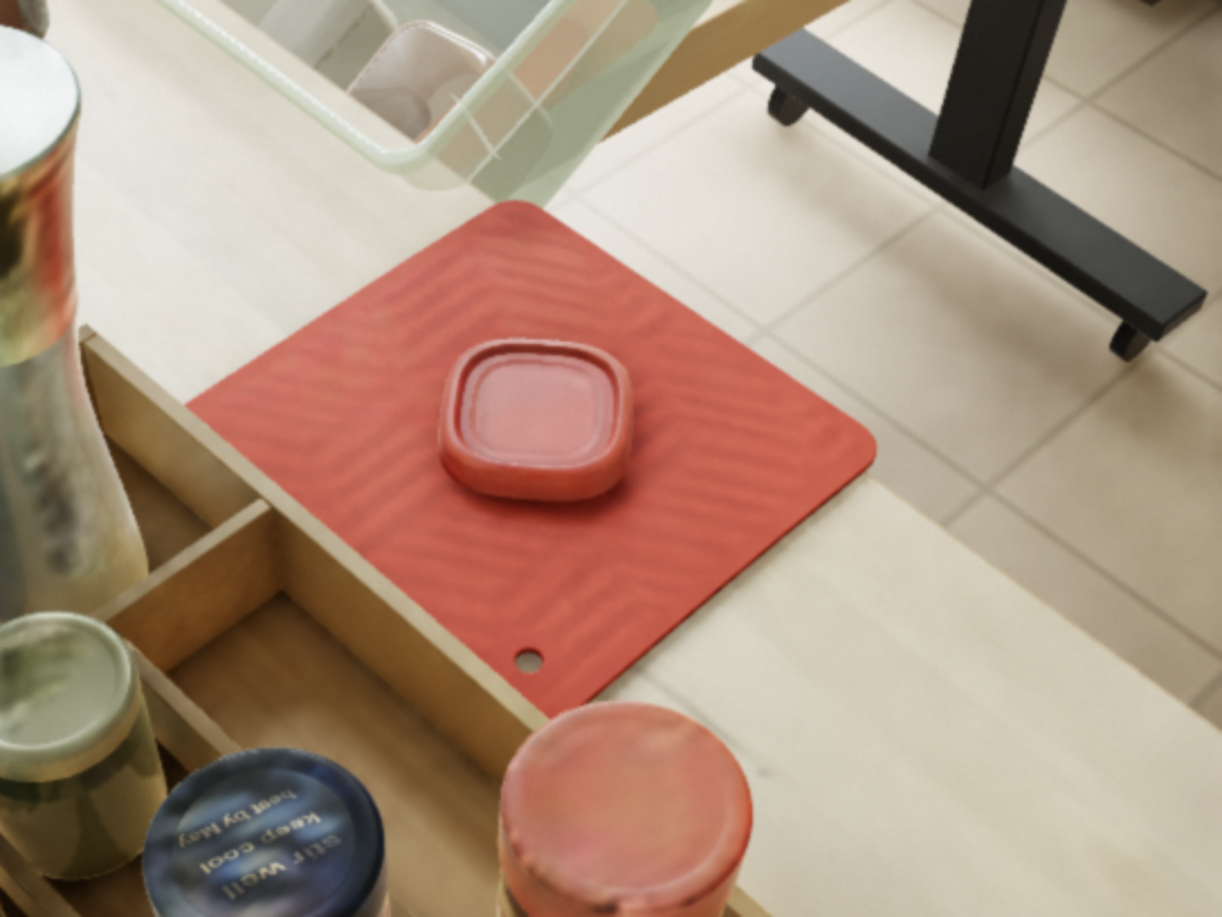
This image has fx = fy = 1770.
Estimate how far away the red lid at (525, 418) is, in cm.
62.1
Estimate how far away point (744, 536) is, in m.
0.604
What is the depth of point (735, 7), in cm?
87.5
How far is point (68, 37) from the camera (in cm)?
76.0
